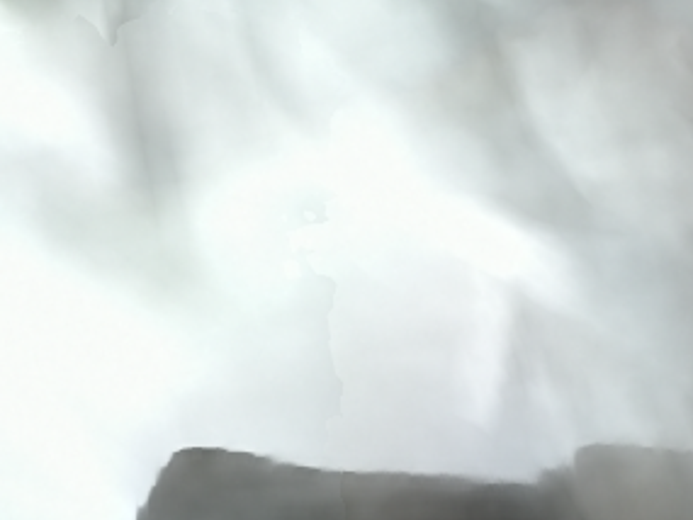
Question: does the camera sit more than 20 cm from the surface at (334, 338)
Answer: no

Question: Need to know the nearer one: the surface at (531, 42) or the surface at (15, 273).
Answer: the surface at (15, 273)

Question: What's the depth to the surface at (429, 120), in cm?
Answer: 12.0 cm

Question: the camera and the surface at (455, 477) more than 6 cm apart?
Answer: yes

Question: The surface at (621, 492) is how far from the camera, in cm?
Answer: 11.7 cm

